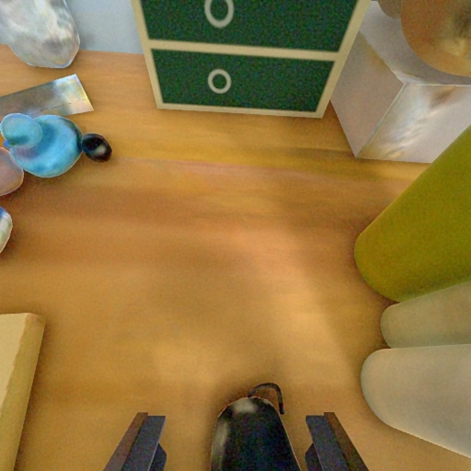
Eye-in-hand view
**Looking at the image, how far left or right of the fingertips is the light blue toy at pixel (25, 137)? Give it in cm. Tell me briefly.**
About 13.9 centimetres left.

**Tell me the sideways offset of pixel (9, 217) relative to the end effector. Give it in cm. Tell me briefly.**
Around 14.8 centimetres left.

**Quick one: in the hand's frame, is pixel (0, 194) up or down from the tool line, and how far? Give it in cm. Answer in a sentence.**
Move 10.6 centimetres up.

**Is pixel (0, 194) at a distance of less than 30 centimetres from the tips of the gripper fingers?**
Yes.

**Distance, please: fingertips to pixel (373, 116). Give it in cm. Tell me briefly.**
Close to 22.0 centimetres.

